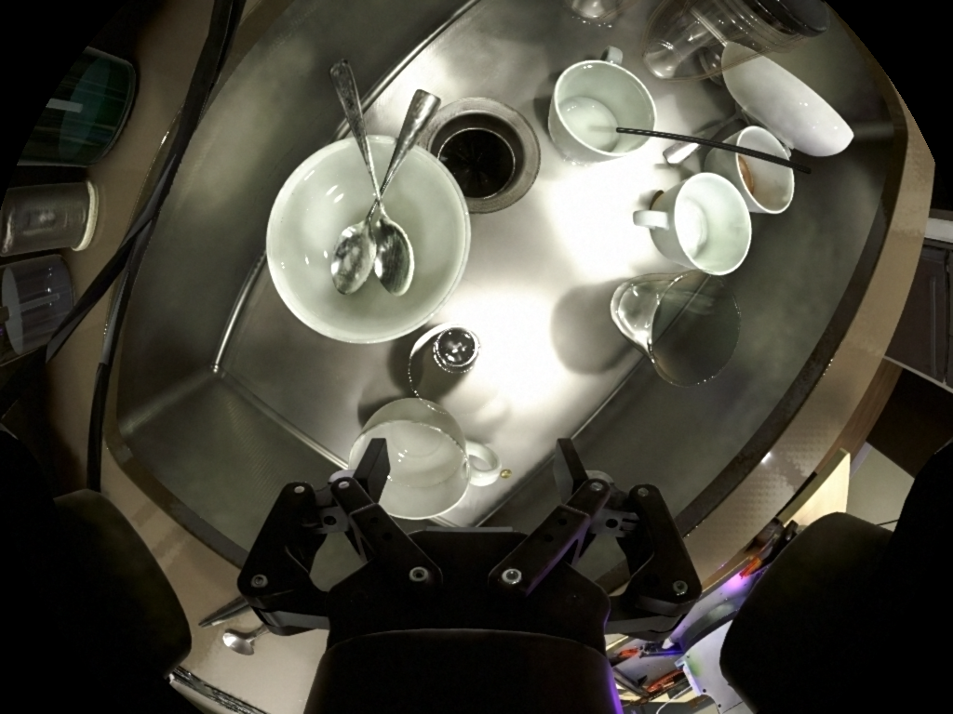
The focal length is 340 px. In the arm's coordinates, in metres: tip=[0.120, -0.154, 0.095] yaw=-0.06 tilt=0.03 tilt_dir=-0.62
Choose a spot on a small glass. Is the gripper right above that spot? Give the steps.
Small glass: at (464, 363)
Spot straight below the gripper: (469, 356)
Gap right in the image ≈ -0.004 m
Gap up in the image ≈ -0.007 m
Image right, in the arm's axes = (cos(yaw), sin(yaw)) = (cos(-0.06), sin(-0.06)) = (0.998, -0.060)
Image up, in the arm's axes = (-sin(yaw), cos(yaw)) = (0.060, 0.998)
Move = gap right * image right + gap up * image up = -0.004 * (0.998, -0.060) + (-0.007) * (0.060, 0.998) = (-0.004, -0.007) m
Goal = tip + move = (0.120, -0.154) + (-0.004, -0.007) = (0.116, -0.161) m
Distance to move = sqrt((-0.004)^2 + (-0.007)^2) = 0.008 m
Lined up (within 0.02 m)? 0.008 < 0.02, so yes
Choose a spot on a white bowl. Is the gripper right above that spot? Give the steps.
White bowl: at (358, 262)
Spot straight below the gripper: (469, 356)
Gap right in the image ≈ -0.088 m
Gap up in the image ≈ 0.093 m
Image right, in the arm's axes = (cos(yaw), sin(yaw)) = (cos(-0.06), sin(-0.06)) = (0.998, -0.060)
Image up, in the arm's axes = (-sin(yaw), cos(yaw)) = (0.060, 0.998)
Move = gap right * image right + gap up * image up = -0.088 * (0.998, -0.060) + 0.093 * (0.060, 0.998) = (-0.082, 0.098) m
Goal = tip + move = (0.120, -0.154) + (-0.082, 0.098) = (0.038, -0.056) m
Distance to move = sqrt((-0.082)^2 + 0.098^2) = 0.128 m
Lined up (within 0.02 m)? 0.128 >= 0.02, so no
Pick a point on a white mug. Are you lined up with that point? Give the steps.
White mug: at (578, 90)
Spot straight below the gripper: (469, 356)
Gap right in the image ≈ 0.087 m
Gap up in the image ≈ 0.236 m
Image right, in the arm's axes = (cos(yaw), sin(yaw)) = (cos(-0.06), sin(-0.06)) = (0.998, -0.060)
Image up, in the arm's axes = (-sin(yaw), cos(yaw)) = (0.060, 0.998)
Move = gap right * image right + gap up * image up = 0.087 * (0.998, -0.060) + 0.236 * (0.060, 0.998) = (0.101, 0.230) m
Goal = tip + move = (0.120, -0.154) + (0.101, 0.230) = (0.221, 0.076) m
Distance to move = sqrt(0.101^2 + 0.230^2) = 0.251 m
Lined up (within 0.02 m)? 0.251 >= 0.02, so no
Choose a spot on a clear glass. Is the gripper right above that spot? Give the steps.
Clear glass: at (687, 320)
Spot straight below the gripper: (469, 356)
Gap right in the image ≈ 0.200 m
Gap up in the image ≈ 0.046 m
Image right, in the arm's axes = (cos(yaw), sin(yaw)) = (cos(-0.06), sin(-0.06)) = (0.998, -0.060)
Image up, in the arm's axes = (-sin(yaw), cos(yaw)) = (0.060, 0.998)
Move = gap right * image right + gap up * image up = 0.200 * (0.998, -0.060) + 0.046 * (0.060, 0.998) = (0.202, 0.034) m
Goal = tip + move = (0.120, -0.154) + (0.202, 0.034) = (0.322, -0.120) m
Distance to move = sqrt(0.202^2 + 0.034^2) = 0.205 m
Lined up (within 0.02 m)? 0.205 >= 0.02, so no
